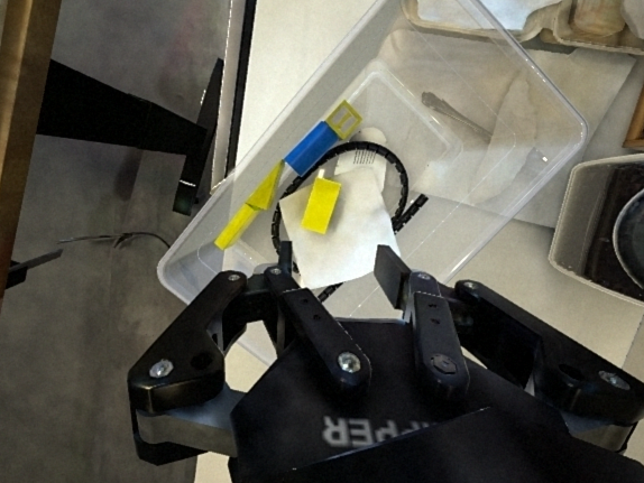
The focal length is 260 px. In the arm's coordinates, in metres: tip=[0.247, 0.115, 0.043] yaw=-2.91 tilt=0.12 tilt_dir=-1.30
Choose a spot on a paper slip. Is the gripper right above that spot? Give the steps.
Paper slip: at (348, 163)
Spot straight below the gripper: (314, 216)
Gap right in the picture ≈ 0.039 m
Gap up in the picture ≈ 0.063 m
Picture right, in the arm's axes = (cos(yaw), sin(yaw)) = (cos(-2.91), sin(-2.91)) = (-0.973, -0.230)
Picture up, in the arm's axes = (-sin(yaw), cos(yaw)) = (0.230, -0.973)
Move = gap right × picture right + gap up × picture up = 0.039 × (-0.973, -0.230) + 0.063 × (0.230, -0.973) = (-0.023, -0.070) m
Goal = tip + move = (0.247, 0.115) + (-0.023, -0.070) = (0.224, 0.045) m
Distance to move = √((-0.023)² + (-0.070)²) = 0.074 m
Lined up (within 0.02 m)? 0.074 ≥ 0.02, so no
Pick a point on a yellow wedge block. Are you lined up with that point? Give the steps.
Yellow wedge block: at (269, 183)
Spot straight below the gripper: (314, 216)
Gap right in the picture ≈ -0.052 m
Gap up in the picture ≈ 0.036 m
Picture right, in the arm's axes = (cos(yaw), sin(yaw)) = (cos(-2.91), sin(-2.91)) = (-0.973, -0.230)
Picture up, in the arm's axes = (-sin(yaw), cos(yaw)) = (0.230, -0.973)
Move = gap right × picture right + gap up × picture up = -0.052 × (-0.973, -0.230) + 0.036 × (0.230, -0.973) = (0.059, -0.023) m
Goal = tip + move = (0.247, 0.115) + (0.059, -0.023) = (0.306, 0.092) m
Distance to move = √(0.059² + (-0.023)²) = 0.063 m
Lined up (within 0.02 m)? 0.063 ≥ 0.02, so no
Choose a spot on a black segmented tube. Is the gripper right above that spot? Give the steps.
Black segmented tube: at (383, 150)
Spot straight below the gripper: (314, 216)
Gap right in the picture ≈ 0.075 m
Gap up in the picture ≈ 0.079 m
Picture right, in the arm's axes = (cos(yaw), sin(yaw)) = (cos(-2.91), sin(-2.91)) = (-0.973, -0.230)
Picture up, in the arm's axes = (-sin(yaw), cos(yaw)) = (0.230, -0.973)
Move = gap right × picture right + gap up × picture up = 0.075 × (-0.973, -0.230) + 0.079 × (0.230, -0.973) = (-0.055, -0.094) m
Goal = tip + move = (0.247, 0.115) + (-0.055, -0.094) = (0.192, 0.021) m
Distance to move = √((-0.055)² + (-0.094)²) = 0.109 m
Lined up (within 0.02 m)? 0.109 ≥ 0.02, so no
